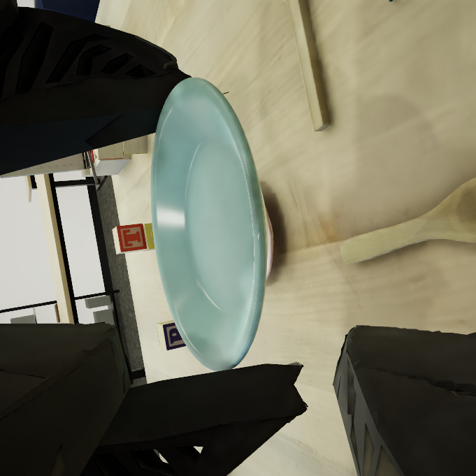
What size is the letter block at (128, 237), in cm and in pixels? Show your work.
True span ≈ 3.0 cm
Endpoints: (127, 225), (131, 252)
Span in pixels = sqrt((131 - 127)^2 + (252 - 225)^2) = 27 px
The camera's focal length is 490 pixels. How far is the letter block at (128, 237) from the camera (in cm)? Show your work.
Depth = focal length * true span / span in pixels = 490 * 3.0 / 27 = 54.4 cm
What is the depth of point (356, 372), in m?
0.063
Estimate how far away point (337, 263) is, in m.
0.276
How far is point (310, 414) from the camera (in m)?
0.332
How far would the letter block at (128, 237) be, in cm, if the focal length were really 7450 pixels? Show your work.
Depth = focal length * true span / span in pixels = 7450 * 3.0 / 27 = 827.8 cm
